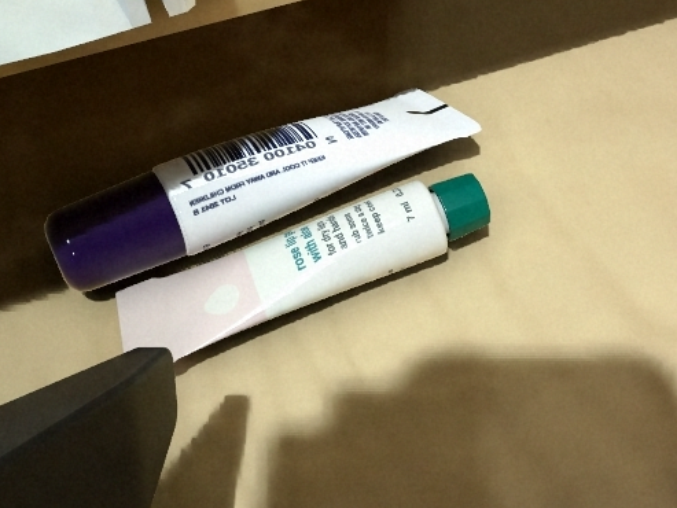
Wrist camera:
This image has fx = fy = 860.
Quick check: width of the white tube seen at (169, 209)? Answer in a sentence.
The physical width of the white tube seen at (169, 209) comes out to 0.7 inches.
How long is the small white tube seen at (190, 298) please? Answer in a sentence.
Judging from the image, the small white tube seen at (190, 298) is about 2.4 inches long.
